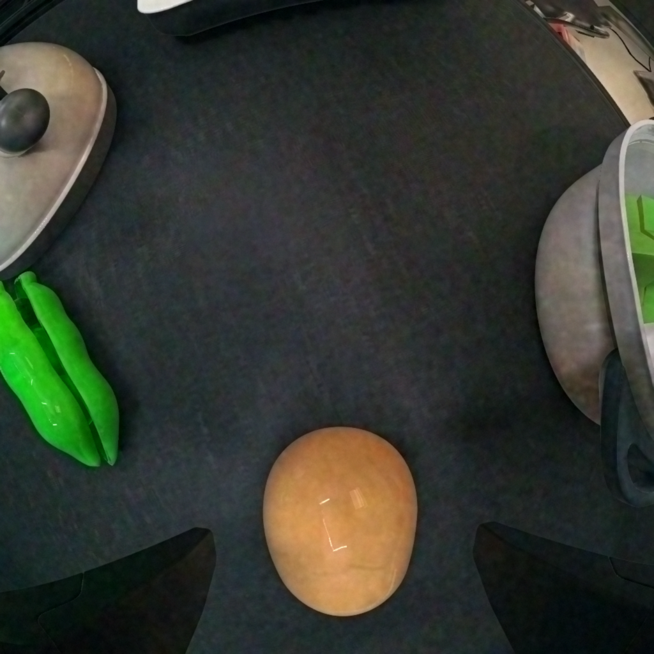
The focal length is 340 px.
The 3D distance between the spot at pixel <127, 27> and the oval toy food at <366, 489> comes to 0.265 meters.
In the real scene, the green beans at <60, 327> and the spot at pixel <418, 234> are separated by 0.129 meters, point to point.
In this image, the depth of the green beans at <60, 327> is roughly 0.091 meters.
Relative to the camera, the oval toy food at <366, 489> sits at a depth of 0.067 meters.
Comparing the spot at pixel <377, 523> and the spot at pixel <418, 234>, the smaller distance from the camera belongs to the spot at pixel <377, 523>.
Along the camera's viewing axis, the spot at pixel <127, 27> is 0.124 meters out.
